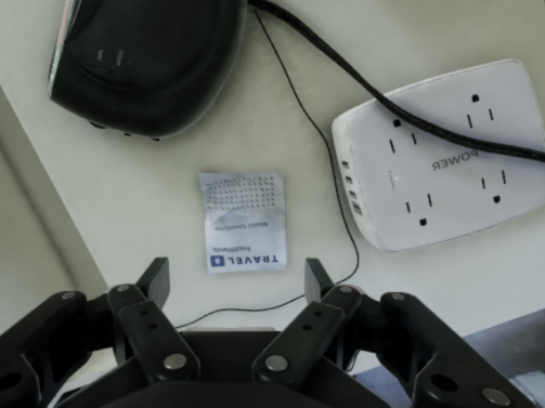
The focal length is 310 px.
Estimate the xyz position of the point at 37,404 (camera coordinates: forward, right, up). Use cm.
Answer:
(7.3, -5.9, -5.0)

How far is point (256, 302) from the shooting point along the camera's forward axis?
9.72 inches

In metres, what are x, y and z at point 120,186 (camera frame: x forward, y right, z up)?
(0.220, -0.111, 0.013)

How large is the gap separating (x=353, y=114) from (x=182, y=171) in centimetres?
12.1

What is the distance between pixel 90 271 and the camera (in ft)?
1.362

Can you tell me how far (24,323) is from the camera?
9.4 centimetres

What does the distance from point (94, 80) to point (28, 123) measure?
0.286 feet

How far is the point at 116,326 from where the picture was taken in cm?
10.7

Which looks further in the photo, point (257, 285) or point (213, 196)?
point (257, 285)

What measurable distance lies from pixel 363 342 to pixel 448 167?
4.92 inches

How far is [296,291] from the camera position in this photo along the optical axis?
0.813ft

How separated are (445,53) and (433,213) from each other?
110mm

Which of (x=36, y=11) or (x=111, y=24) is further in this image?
(x=36, y=11)

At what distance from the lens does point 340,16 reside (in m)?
0.212

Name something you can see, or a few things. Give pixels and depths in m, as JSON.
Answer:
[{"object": "white packet", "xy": [233, 210], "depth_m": 0.225}]

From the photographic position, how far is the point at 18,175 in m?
0.384

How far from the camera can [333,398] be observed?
0.077 m

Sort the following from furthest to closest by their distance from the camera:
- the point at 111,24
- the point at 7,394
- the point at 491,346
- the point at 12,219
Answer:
the point at 491,346
the point at 12,219
the point at 111,24
the point at 7,394
